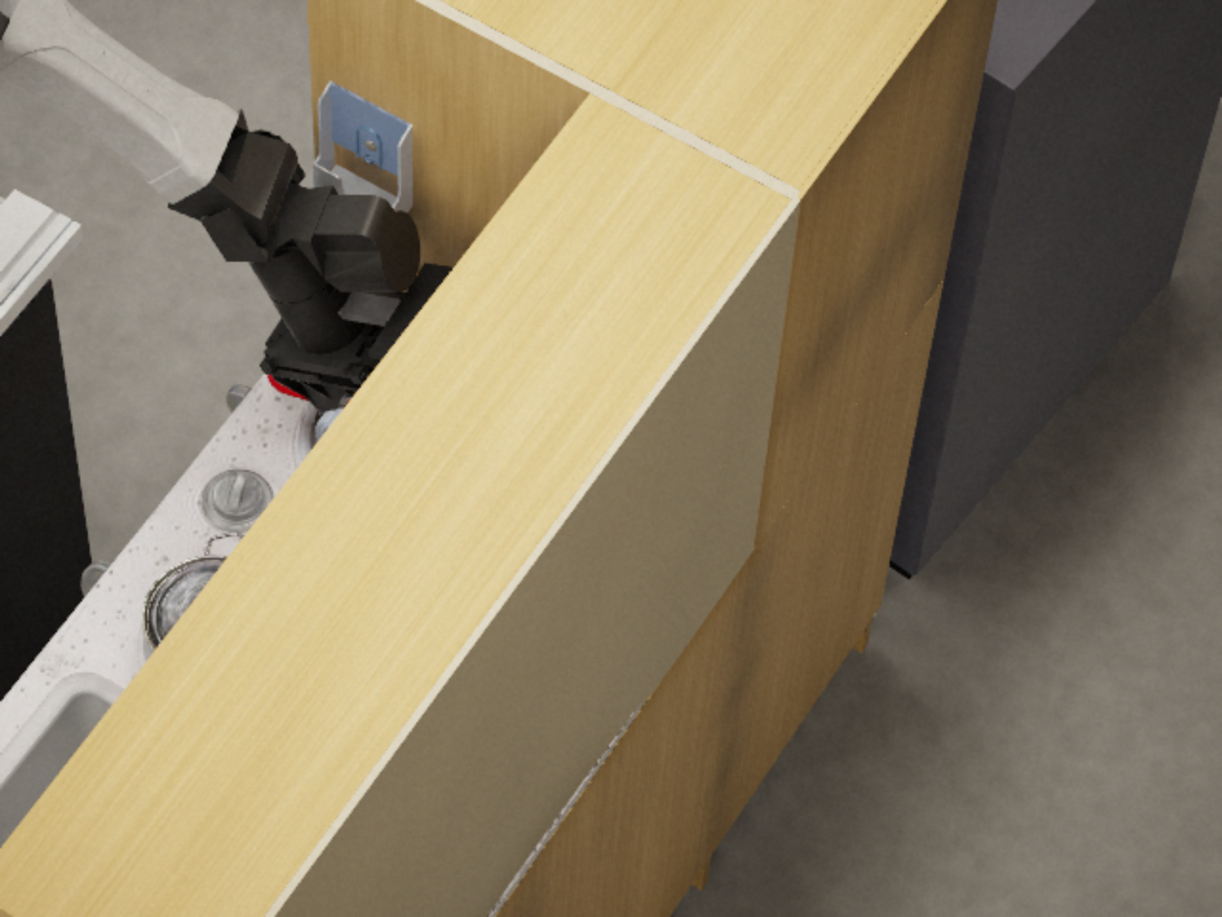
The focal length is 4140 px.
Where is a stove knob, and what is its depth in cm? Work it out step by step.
Pixel: (233, 486)
Edges: (212, 496), (263, 496)
Size in the image = 263 − 212 = 51 px
Physical size ≈ 3.7 cm
Distance from the camera = focal length × physical size / size in the image = 4140 × 3.7 / 51 = 300.4 cm
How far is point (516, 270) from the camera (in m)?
2.66
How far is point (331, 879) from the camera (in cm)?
249.0
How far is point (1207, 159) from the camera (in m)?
4.03
